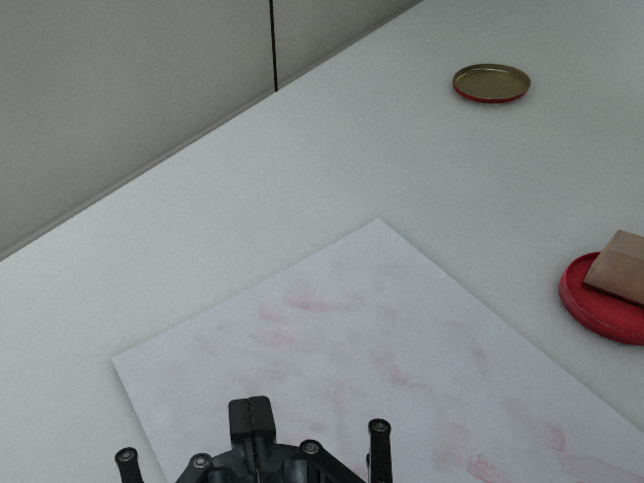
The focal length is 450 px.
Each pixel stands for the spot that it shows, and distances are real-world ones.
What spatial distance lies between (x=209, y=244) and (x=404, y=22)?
16.08 inches

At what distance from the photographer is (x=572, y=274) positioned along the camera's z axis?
0.310 m

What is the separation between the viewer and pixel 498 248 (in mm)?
333

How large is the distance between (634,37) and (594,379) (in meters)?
0.423

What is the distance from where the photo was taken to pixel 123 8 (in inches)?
12.99

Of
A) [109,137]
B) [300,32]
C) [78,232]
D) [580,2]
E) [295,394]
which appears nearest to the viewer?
[295,394]

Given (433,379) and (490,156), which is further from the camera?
(490,156)

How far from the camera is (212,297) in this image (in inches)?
11.69

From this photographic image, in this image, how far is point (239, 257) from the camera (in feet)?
1.060

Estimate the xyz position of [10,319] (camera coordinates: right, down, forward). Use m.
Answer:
(-0.216, 0.053, 0.278)

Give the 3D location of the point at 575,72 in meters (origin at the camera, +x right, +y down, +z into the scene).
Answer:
(0.230, -0.154, 0.499)

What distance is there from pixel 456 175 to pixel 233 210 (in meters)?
0.178

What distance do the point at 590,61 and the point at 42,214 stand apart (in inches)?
20.79

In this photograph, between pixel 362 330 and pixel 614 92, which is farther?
pixel 614 92

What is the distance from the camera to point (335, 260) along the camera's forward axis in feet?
1.051

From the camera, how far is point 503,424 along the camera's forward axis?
24.2 cm

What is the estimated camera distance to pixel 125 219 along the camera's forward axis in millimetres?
351
